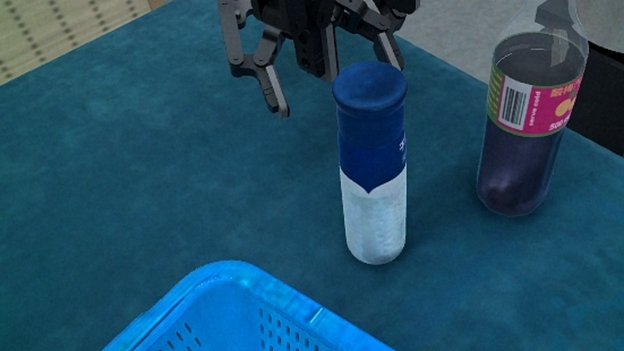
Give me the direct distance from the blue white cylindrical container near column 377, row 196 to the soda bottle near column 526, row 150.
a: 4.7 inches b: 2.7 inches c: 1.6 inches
a
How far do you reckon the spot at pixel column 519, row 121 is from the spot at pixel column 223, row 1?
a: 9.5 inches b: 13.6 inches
a
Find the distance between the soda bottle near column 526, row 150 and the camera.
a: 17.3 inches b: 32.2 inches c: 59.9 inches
a
